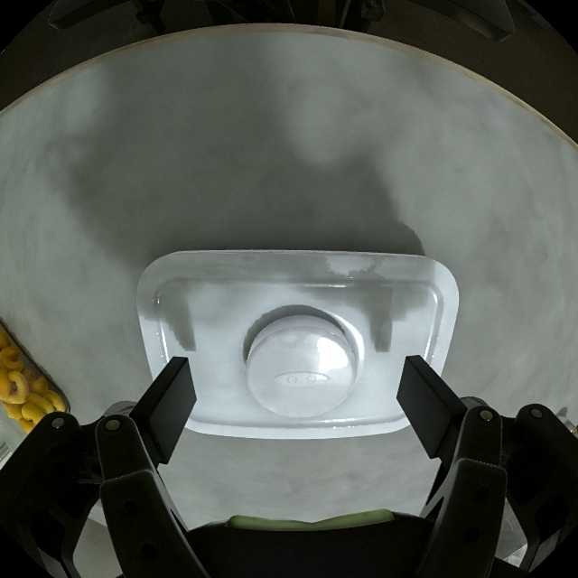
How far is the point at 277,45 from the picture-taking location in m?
0.10

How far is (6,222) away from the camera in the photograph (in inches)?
4.86

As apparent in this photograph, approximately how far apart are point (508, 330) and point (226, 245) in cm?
21.7

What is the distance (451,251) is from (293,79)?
0.14m

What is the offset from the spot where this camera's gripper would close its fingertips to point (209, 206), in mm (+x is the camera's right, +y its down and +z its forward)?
(-47, -77, 21)

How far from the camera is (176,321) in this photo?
0.369 feet

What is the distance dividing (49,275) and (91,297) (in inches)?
2.03

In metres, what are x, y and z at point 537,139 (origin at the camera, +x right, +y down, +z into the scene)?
(0.197, -0.118, 0.108)

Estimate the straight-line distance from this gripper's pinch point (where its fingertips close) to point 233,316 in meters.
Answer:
0.04

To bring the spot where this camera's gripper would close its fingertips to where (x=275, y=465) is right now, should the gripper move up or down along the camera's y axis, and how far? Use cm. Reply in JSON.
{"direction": "down", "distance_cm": 11.7}

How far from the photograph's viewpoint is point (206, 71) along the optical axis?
106 millimetres

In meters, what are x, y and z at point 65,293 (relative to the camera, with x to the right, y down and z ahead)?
(-0.167, 0.003, 0.141)

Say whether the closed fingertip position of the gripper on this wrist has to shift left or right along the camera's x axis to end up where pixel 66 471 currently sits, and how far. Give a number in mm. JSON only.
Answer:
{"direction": "left", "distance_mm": 73}

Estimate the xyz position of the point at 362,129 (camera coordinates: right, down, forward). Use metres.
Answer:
(0.040, -0.086, 0.117)

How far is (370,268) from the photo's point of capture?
0.10 meters

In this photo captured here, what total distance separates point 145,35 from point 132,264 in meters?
1.33

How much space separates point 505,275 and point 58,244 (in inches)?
12.73

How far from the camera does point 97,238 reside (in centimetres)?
13.1

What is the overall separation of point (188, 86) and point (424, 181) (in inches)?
5.82

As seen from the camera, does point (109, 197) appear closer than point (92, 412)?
Yes

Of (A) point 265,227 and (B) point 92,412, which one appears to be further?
(B) point 92,412

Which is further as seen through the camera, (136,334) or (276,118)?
(136,334)

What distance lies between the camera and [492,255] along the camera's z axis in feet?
0.44

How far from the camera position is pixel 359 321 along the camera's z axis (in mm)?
112

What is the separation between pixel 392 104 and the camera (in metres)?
0.11
